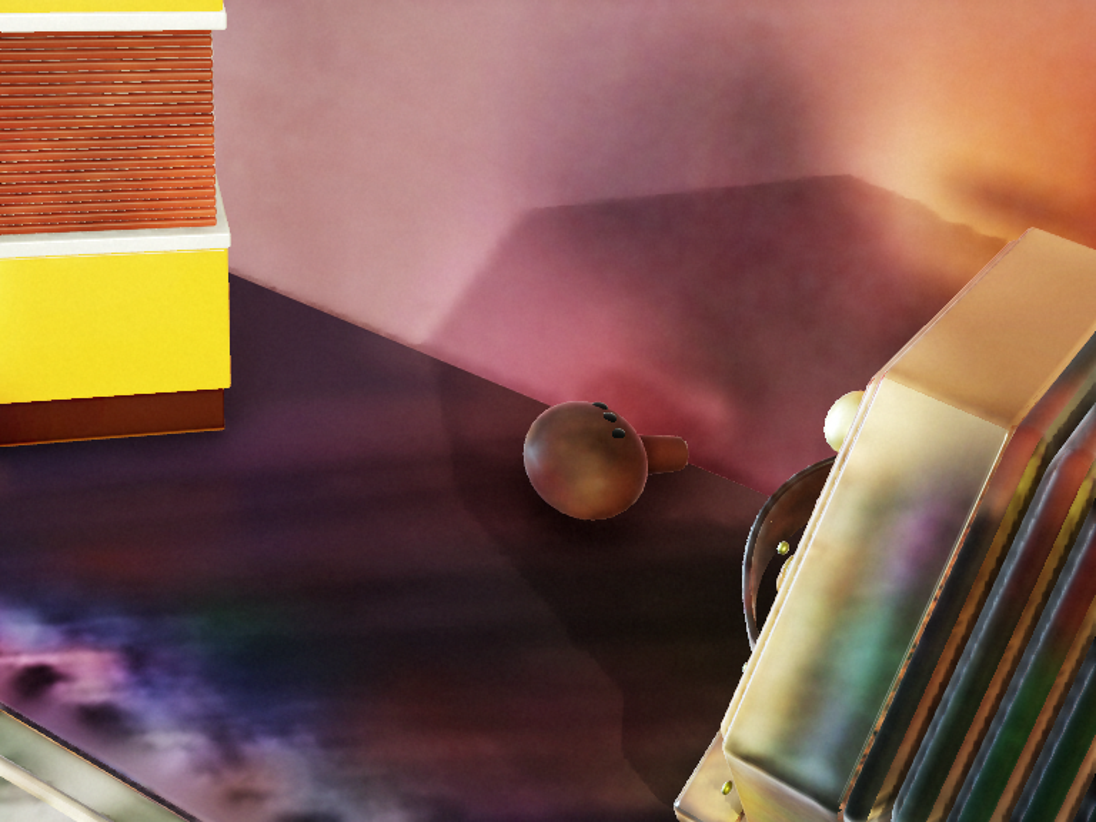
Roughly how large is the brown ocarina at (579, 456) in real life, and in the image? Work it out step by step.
Actual size ≈ 4.4 cm
Edges: (528, 433), (644, 485)
Apparent size = √((644 - 528)² + (485 - 433)²) = 127 px
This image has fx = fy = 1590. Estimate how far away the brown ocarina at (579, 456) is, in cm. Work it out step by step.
Distance = focal length · actual size / apparent size = 1590 · 4.4 / 127 = 55.1 cm
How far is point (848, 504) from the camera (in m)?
0.350
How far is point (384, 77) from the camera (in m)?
0.584
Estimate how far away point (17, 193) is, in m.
0.498
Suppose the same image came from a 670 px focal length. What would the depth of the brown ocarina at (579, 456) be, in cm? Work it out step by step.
Distance = focal length · actual size / apparent size = 670 · 4.4 / 127 = 23.2 cm
